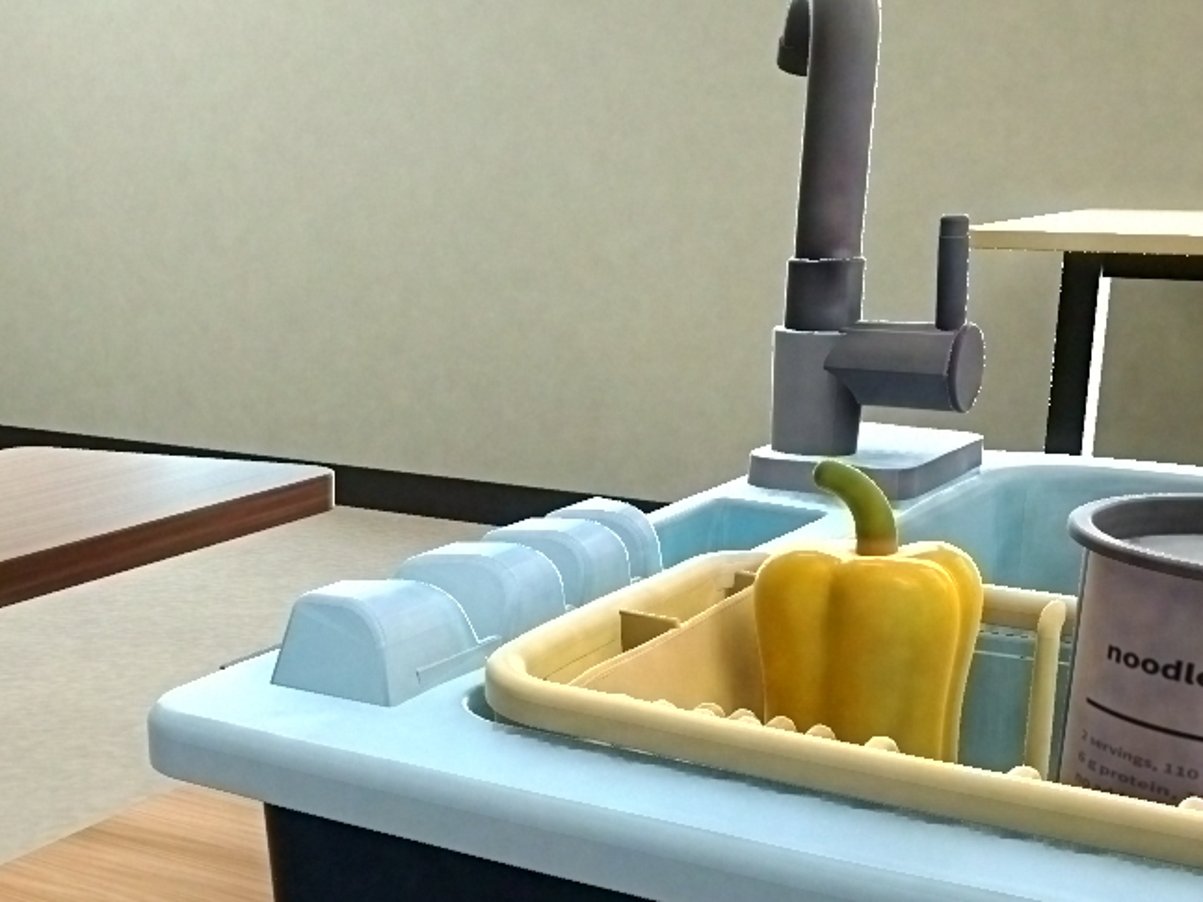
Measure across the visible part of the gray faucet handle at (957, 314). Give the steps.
Physical size ≈ 5.6 cm
Edges: (945, 216), (969, 408)
Size in pixels = √((969 − 945)² + (408 − 216)²) = 193 px
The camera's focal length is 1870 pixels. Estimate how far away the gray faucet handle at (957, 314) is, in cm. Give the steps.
Depth = focal length × physical size ÷ size in pixels = 1870 × 5.6 ÷ 193 = 54.3 cm
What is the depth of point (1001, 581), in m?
0.602
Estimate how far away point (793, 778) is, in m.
0.311
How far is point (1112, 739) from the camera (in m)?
0.319
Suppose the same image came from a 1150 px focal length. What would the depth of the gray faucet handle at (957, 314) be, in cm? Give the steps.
Depth = focal length × physical size ÷ size in pixels = 1150 × 5.6 ÷ 193 = 33.4 cm
